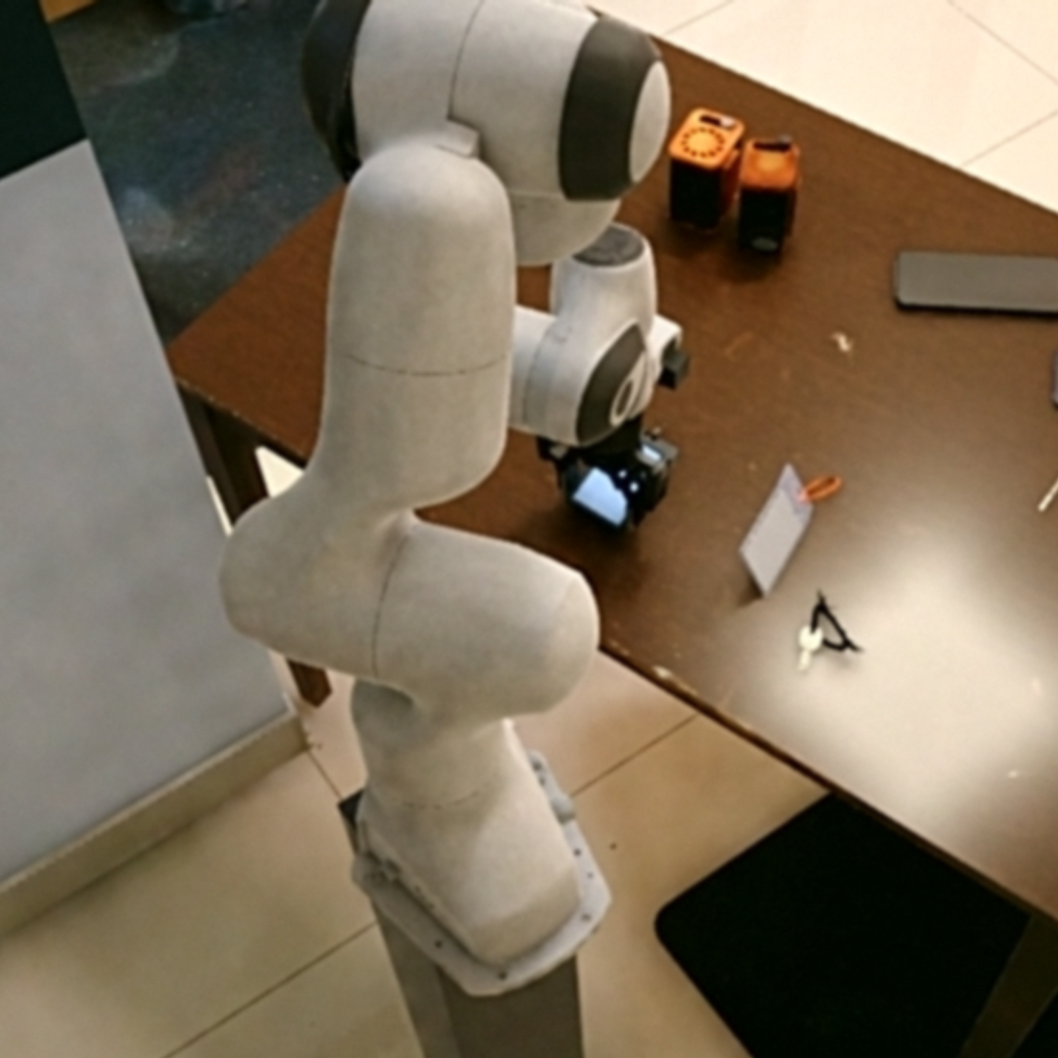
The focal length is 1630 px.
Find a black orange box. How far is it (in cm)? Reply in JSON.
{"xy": [714, 152], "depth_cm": 172.8}
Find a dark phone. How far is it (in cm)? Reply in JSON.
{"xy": [920, 283], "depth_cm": 173.6}
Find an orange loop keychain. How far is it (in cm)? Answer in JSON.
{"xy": [787, 514], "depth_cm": 156.2}
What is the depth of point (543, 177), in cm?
93.2
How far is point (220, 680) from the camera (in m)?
2.09
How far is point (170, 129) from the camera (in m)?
3.02
